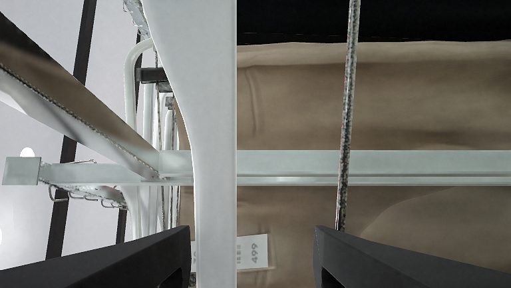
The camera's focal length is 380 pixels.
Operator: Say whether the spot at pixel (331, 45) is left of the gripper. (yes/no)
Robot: no
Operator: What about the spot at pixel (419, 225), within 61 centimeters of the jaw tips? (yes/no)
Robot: yes
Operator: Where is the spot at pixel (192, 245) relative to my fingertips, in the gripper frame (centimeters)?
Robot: left: 8.0 centimeters; down: 19.4 centimeters; forward: 33.0 centimeters
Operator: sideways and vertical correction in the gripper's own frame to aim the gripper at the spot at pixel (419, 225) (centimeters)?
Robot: right: 21.2 centimeters; down: 16.9 centimeters
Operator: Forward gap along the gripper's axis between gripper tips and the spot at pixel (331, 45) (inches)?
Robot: approximately 16.8 inches
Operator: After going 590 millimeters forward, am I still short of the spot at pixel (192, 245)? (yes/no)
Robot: no
